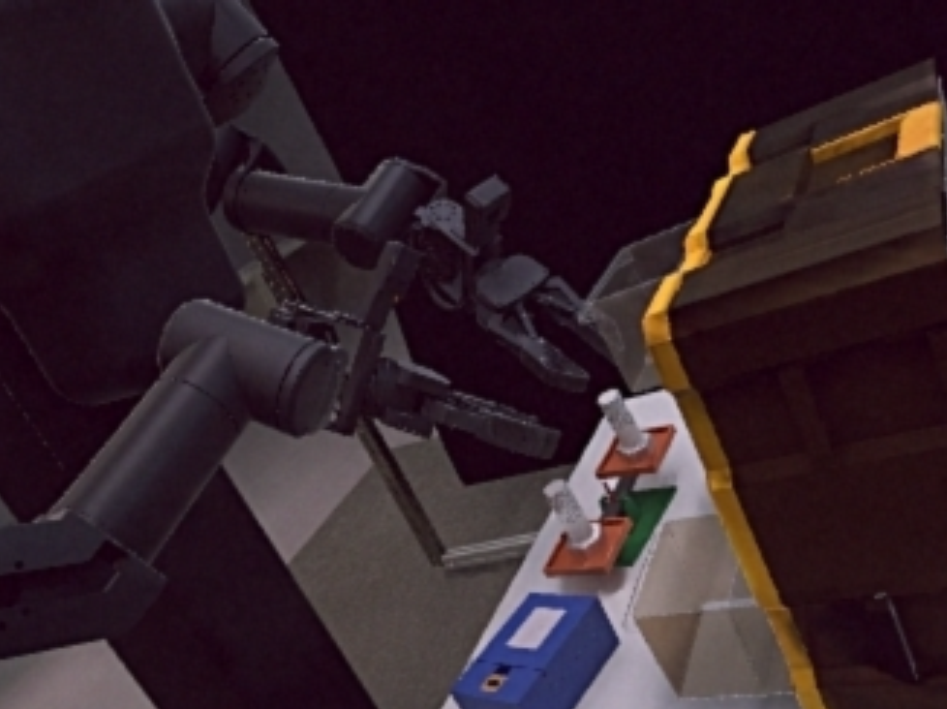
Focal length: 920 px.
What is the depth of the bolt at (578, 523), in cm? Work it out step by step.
Real size ≈ 8.2 cm
Edges: (556, 479), (593, 554)
Size in the image = √((593 - 556)² + (554 - 479)²) = 84 px
Depth = focal length · real size / size in the image = 920 · 8.2 / 84 = 89.8 cm
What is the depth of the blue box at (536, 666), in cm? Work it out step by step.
Real size ≈ 8.9 cm
Edges: (494, 636), (580, 697)
Size in the image = √((580 - 494)² + (697 - 636)²) = 105 px
Depth = focal length · real size / size in the image = 920 · 8.9 / 105 = 78.0 cm
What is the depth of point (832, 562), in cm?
52.9
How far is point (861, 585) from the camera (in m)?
0.529
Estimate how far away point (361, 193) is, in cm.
107.1
